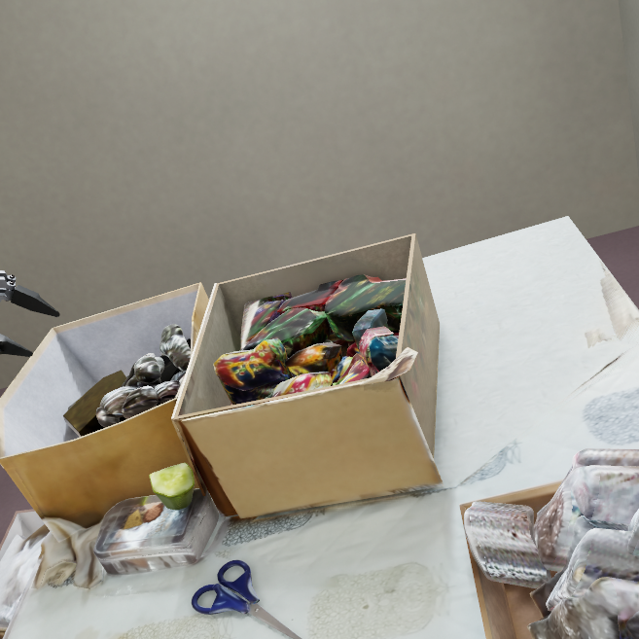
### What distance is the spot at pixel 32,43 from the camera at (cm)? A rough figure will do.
249

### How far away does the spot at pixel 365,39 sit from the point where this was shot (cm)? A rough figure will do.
242

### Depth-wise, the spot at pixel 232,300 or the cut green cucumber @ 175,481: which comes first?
cut green cucumber @ 175,481

